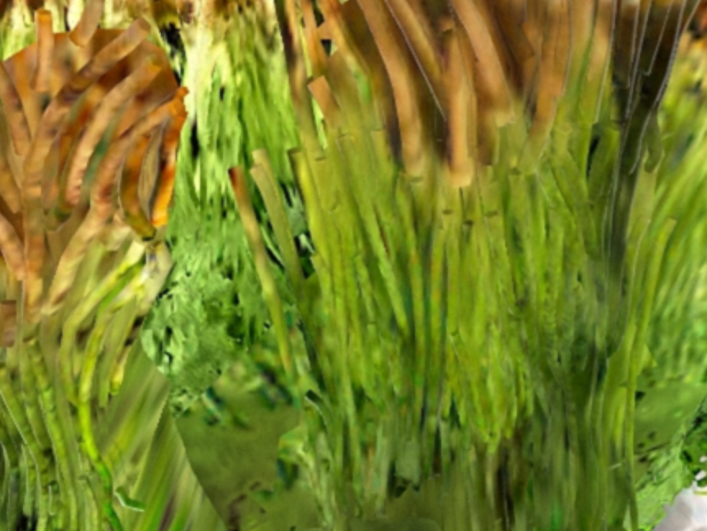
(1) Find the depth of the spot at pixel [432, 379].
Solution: 20.5 cm.
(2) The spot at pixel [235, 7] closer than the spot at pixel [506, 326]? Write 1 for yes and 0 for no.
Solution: 0
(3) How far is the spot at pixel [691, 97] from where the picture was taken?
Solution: 20.0 cm.
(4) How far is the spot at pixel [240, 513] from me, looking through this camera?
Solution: 31.2 cm.
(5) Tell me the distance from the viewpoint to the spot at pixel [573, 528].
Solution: 21.0 cm.
